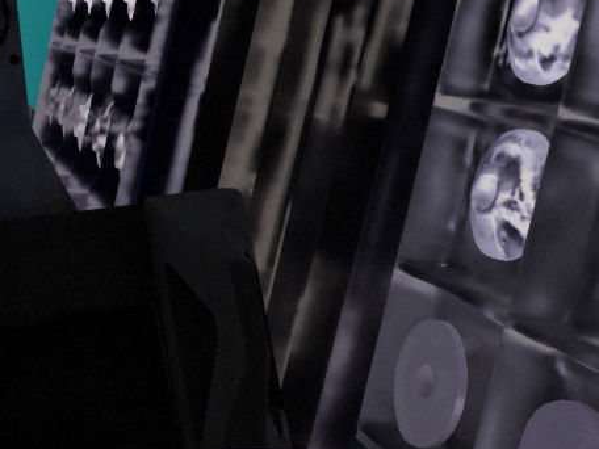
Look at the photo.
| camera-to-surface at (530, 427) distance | 28.3 cm |
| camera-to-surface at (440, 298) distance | 35.5 cm |
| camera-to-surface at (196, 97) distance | 40.7 cm |
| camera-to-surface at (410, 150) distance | 43.7 cm |
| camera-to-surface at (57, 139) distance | 61.5 cm |
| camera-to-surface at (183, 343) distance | 20.7 cm |
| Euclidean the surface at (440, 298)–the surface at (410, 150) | 9.7 cm |
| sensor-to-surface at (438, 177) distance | 35.3 cm |
